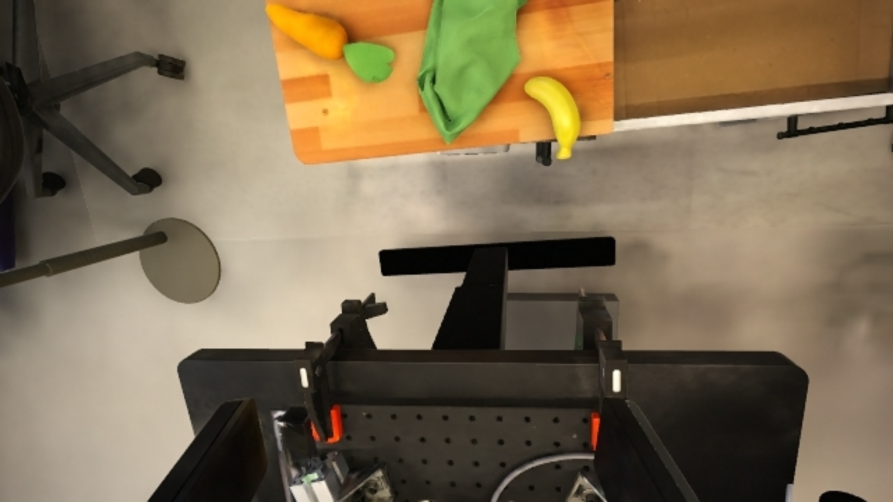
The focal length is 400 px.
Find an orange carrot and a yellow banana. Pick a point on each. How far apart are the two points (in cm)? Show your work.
Orange carrot: pixel (316, 31), depth ≈ 44.6 cm
Yellow banana: pixel (561, 115), depth ≈ 43.1 cm
Gap in the image plane ≈ 28.6 cm
Depth gap = 44.6 - 43.1 = 1.5 cm
Total distance = √(gap in the image plane² + depth gap²) = √(28.6² + 1.5²) = 28.6 cm
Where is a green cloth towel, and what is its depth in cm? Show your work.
Position in the image: (466, 60)
Opposite edges: (422, 57), (509, 77)
Apparent span = √((509 - 422)² + (77 - 57)²) = 89 px
Physical span ≈ 10.1 cm
Distance from the camera = focal length × physical span / apparent span = 400 × 10.1 / 89 = 45.4 cm
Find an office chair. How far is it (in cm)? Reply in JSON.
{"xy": [36, 110], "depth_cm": 102.1}
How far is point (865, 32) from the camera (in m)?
0.467
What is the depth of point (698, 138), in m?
0.950
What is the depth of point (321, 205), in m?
1.147
